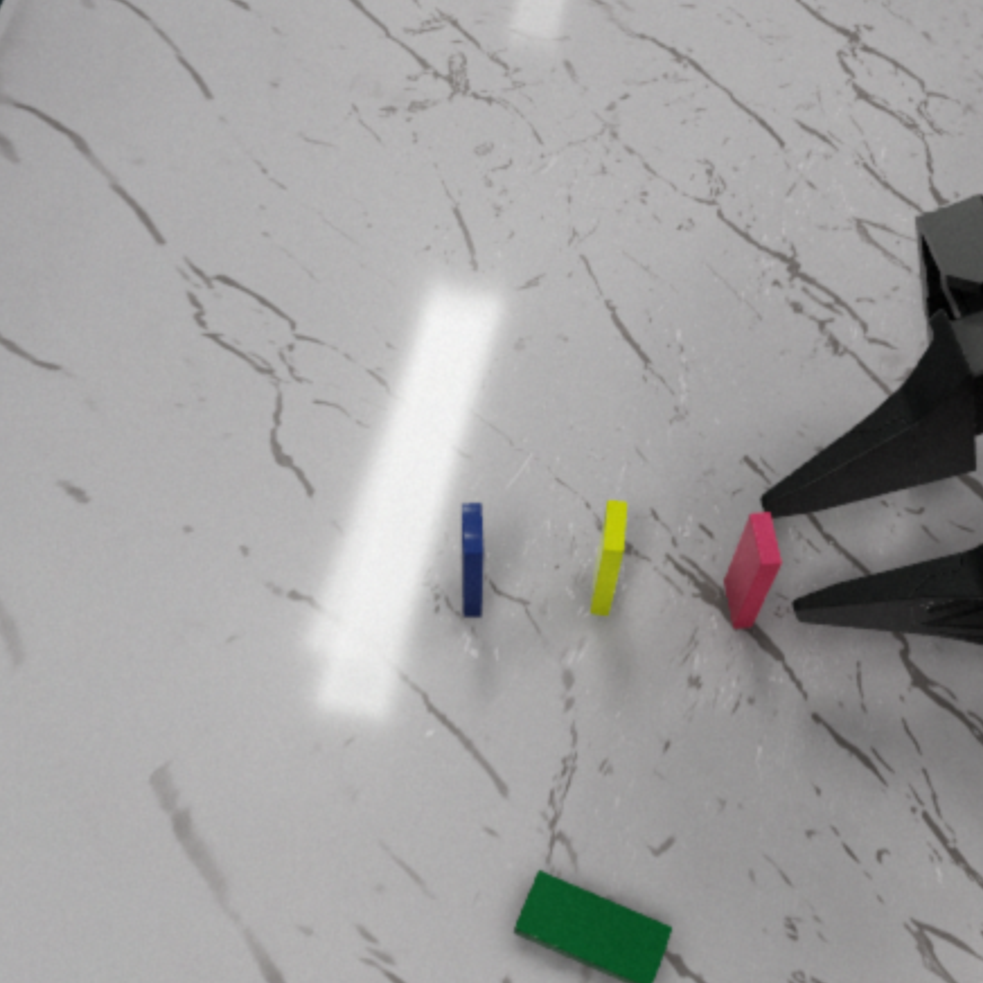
(1) What is the longest dimension of the green domino near x=596, y=920 in cm? Spell it out.
Solution: four centimetres
(2) Ignore everything else; how wide is the green domino near x=596, y=920 in cm? Spell it out.
Solution: two centimetres
(3) From where this photo was taken, how far away is the green domino near x=596, y=920 in cm? Spell it out.
Solution: thirty-four centimetres
(4) Please tell me the depth of the crimson domino near x=758, y=573 as seen from the camera. Use cm. Spell it out.
Solution: thirty-six centimetres
